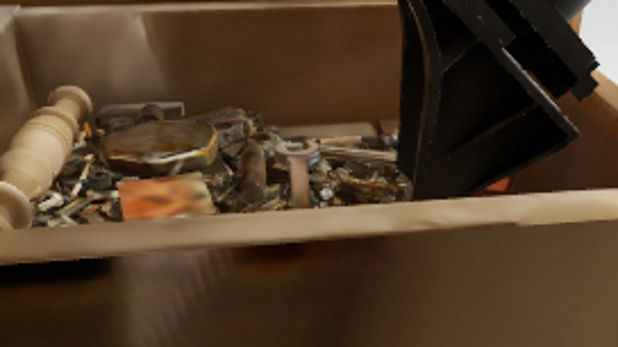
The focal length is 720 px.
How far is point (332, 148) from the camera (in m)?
0.446
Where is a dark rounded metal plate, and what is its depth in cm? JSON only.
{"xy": [201, 139], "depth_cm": 41.6}
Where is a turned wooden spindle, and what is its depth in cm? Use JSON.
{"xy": [46, 130], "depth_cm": 37.7}
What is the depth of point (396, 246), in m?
0.220
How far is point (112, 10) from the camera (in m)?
0.445
